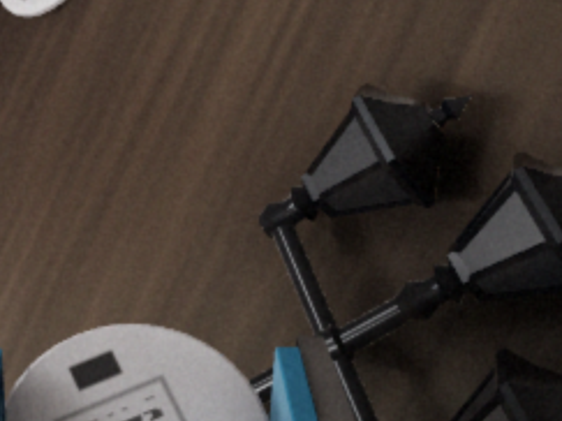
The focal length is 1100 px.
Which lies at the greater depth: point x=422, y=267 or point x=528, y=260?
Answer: point x=422, y=267
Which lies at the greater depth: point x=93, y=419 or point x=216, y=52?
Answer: point x=216, y=52
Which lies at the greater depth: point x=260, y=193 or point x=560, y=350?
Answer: point x=260, y=193
